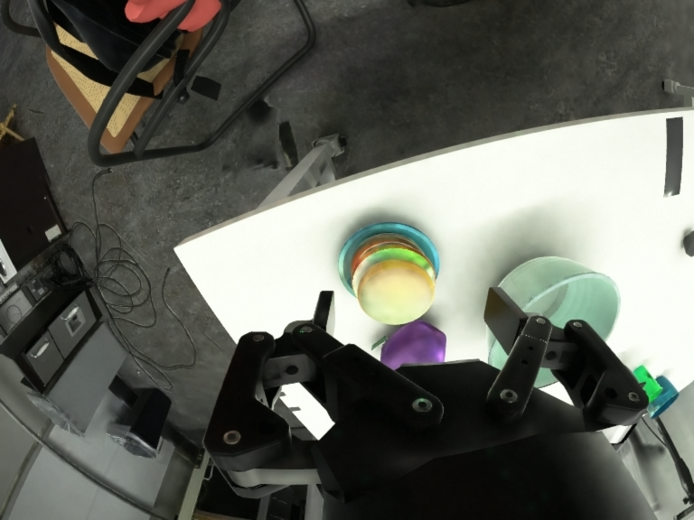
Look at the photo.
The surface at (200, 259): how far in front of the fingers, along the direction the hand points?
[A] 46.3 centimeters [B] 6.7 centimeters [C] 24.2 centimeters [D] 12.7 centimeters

D

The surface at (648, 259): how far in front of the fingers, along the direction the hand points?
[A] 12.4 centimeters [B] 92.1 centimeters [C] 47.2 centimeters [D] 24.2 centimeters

A

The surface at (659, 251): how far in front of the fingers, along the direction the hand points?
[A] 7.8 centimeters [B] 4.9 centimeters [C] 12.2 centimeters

C

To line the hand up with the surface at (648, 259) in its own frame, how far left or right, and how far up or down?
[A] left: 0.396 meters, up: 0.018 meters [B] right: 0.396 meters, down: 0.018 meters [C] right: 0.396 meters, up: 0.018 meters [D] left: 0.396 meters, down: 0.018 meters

B

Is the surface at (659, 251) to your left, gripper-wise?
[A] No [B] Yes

A

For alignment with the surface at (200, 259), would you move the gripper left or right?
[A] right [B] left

B

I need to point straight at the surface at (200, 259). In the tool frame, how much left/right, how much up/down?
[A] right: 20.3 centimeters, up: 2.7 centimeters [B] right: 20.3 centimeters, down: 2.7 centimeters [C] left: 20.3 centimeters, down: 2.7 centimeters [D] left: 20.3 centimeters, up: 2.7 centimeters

C

